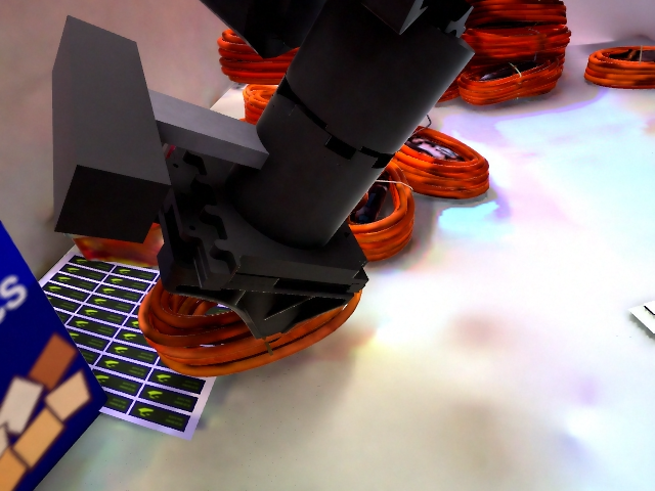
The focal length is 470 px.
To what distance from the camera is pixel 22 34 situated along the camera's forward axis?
1.547 feet

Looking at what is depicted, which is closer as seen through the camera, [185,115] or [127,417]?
[185,115]

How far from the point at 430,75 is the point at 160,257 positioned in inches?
5.13

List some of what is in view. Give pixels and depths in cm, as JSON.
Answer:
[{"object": "white sheet", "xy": [638, 311], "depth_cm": 34.7}, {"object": "orange coil", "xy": [480, 86], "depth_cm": 64.4}]

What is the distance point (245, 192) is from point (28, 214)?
0.396m

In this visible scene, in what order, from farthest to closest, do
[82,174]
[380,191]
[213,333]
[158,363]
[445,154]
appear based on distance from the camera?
[445,154]
[380,191]
[158,363]
[213,333]
[82,174]

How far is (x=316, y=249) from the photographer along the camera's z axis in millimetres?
216

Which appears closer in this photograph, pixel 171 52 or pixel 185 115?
pixel 185 115

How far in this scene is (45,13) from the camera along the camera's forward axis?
19.61 inches

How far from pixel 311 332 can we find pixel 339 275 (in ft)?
0.378

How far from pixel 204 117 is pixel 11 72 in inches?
15.99

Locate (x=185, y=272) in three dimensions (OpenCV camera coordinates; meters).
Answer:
(-0.057, 0.011, 0.187)

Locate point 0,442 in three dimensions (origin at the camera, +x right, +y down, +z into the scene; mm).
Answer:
(-201, 121, 288)

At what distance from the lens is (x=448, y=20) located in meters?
0.156

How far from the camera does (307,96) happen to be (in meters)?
0.172

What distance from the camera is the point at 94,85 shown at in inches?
5.96

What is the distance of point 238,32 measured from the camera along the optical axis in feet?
0.616

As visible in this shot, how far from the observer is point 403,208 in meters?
0.433
